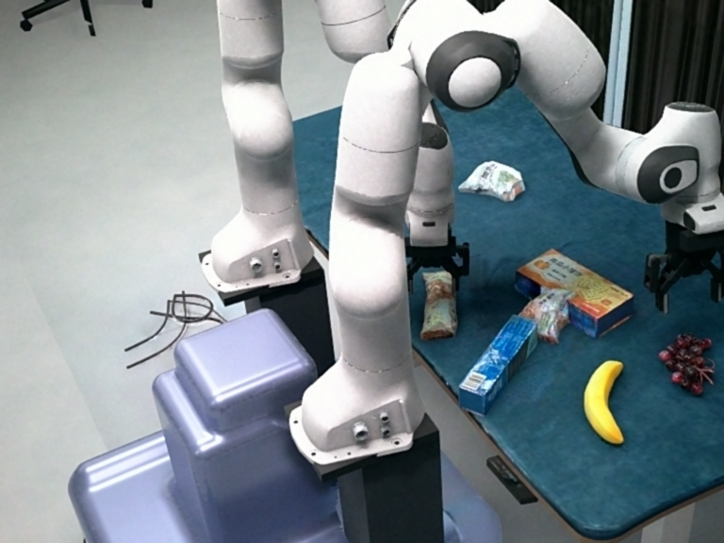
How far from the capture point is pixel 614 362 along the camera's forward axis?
1.758 metres

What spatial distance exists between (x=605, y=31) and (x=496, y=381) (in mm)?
1435

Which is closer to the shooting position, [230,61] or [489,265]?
[230,61]

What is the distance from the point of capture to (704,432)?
165.2 centimetres

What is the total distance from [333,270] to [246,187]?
55.0 centimetres

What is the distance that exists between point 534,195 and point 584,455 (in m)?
0.746

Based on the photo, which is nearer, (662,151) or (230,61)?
(662,151)

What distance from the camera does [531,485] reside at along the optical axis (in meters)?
1.606

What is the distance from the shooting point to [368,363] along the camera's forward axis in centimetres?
158.8

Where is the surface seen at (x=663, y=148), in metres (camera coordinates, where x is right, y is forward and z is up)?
(0.435, 1.507, 0.177)

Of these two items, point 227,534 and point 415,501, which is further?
point 227,534

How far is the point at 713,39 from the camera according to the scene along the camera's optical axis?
6.908ft

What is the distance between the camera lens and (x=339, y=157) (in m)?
1.414

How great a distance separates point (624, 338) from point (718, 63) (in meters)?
0.665

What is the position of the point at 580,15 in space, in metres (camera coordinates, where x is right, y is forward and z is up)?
(0.577, 2.763, 0.677)

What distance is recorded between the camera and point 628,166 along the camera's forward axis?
1523 mm

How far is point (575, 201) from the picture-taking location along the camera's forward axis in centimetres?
219.6
